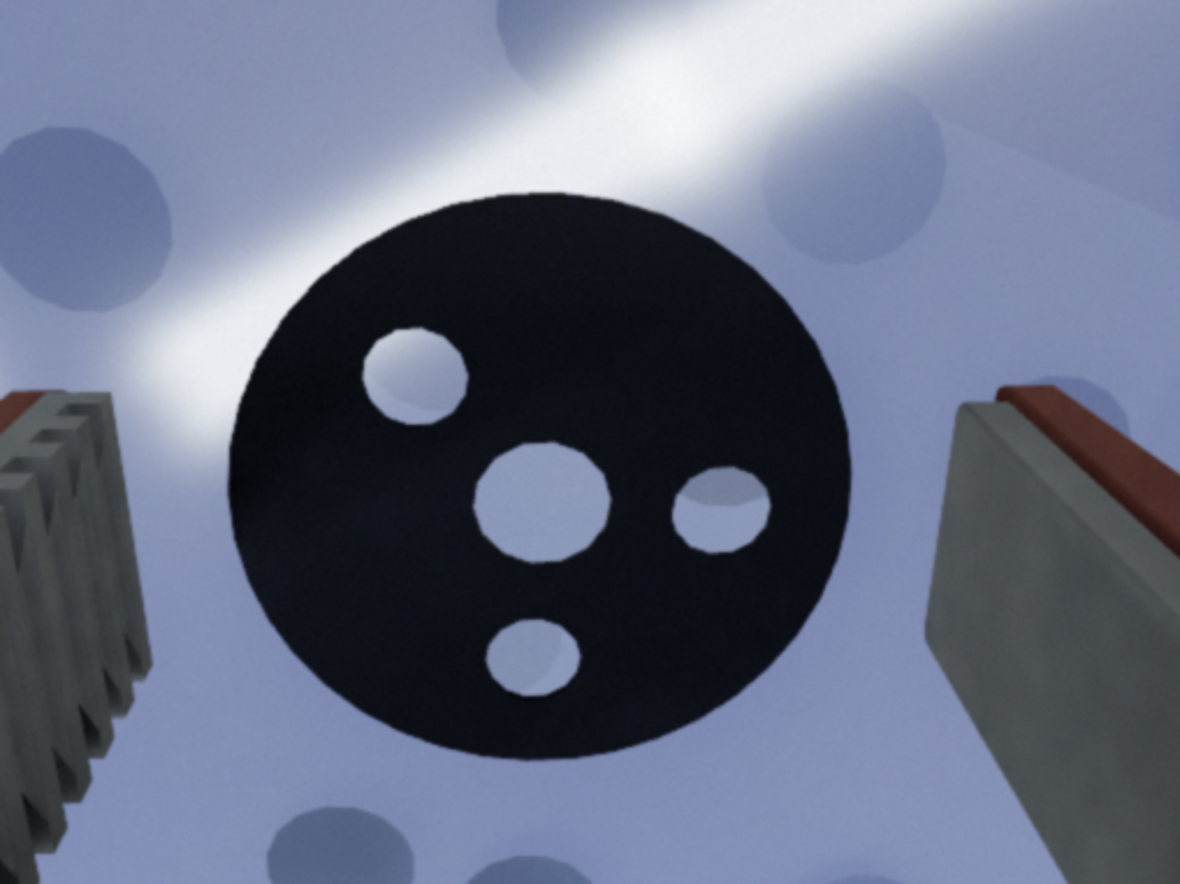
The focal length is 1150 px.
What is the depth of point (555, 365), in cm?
8.2
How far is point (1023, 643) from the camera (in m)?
0.064
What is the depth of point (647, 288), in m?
0.080
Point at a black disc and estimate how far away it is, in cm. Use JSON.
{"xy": [634, 555], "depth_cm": 8.8}
